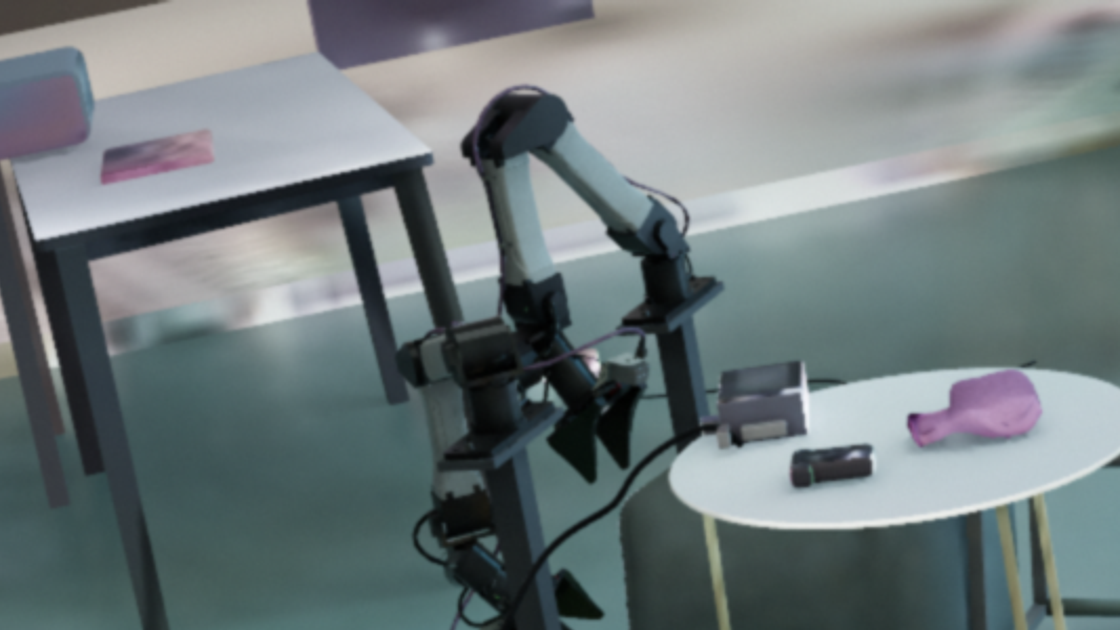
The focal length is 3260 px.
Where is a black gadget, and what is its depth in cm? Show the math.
Location: (814, 469)
Endpoints: (790, 469), (876, 461)
Size in the image = sqrt((876 - 790)^2 + (469 - 461)^2) = 86 px
True size ≈ 8.9 cm
Depth = focal length * true size / size in the image = 3260 * 8.9 / 86 = 337.4 cm
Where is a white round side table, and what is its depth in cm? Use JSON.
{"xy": [1039, 465], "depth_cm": 334.3}
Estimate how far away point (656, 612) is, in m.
4.449
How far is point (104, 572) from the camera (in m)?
5.981
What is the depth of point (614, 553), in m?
5.514
